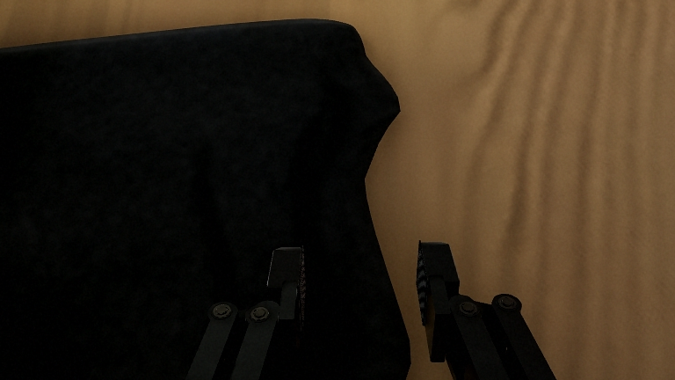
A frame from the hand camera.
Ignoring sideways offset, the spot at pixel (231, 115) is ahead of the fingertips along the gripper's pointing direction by 6.1 cm.
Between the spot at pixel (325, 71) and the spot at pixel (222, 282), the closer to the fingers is the spot at pixel (222, 282).
